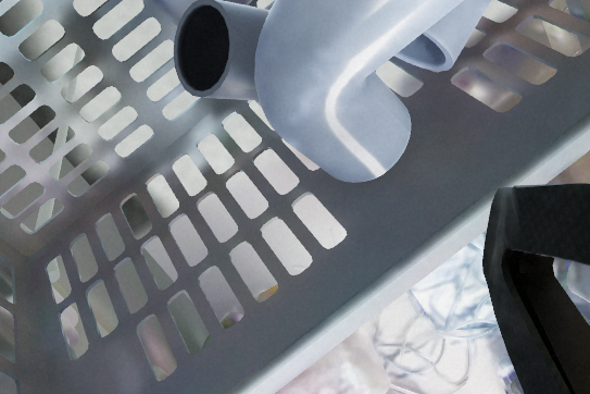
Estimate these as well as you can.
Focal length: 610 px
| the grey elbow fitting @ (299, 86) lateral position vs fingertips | 2.3 centimetres to the right |
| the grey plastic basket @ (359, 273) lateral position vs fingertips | 5.0 centimetres to the right |
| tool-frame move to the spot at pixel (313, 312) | 3.1 centimetres to the right, 9.3 centimetres down and 13.1 centimetres forward |
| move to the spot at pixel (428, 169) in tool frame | 8.3 centimetres to the right, 4.3 centimetres down and 16.6 centimetres forward |
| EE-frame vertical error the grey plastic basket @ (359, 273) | 7.9 centimetres down |
